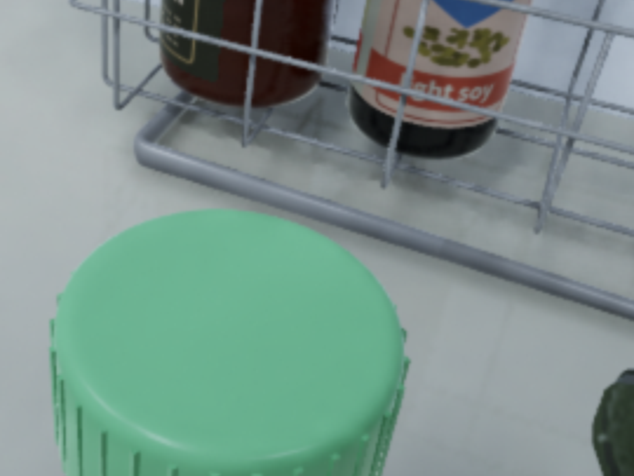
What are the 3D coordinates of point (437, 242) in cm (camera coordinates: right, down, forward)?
(3.5, 0.1, 29.5)

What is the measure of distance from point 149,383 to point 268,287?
0.018 meters

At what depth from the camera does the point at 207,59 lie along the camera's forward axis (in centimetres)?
30.1

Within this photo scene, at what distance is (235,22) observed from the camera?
0.954ft

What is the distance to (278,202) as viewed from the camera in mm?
305

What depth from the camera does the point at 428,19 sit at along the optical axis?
0.273m

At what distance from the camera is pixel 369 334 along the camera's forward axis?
0.097 m

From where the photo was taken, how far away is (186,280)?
0.100 meters

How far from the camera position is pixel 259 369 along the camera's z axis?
0.092 m

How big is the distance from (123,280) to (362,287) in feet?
0.083

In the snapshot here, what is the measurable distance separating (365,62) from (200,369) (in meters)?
0.217

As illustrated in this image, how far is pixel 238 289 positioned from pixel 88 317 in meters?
0.016

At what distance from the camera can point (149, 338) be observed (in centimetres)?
9.3

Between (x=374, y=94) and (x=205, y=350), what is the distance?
0.699ft

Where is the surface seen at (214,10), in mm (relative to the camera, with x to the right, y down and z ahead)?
(-32, -71, 289)

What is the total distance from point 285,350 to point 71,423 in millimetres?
22

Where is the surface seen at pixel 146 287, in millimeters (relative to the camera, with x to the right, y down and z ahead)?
(-18, 5, 98)

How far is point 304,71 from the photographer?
1.023 feet
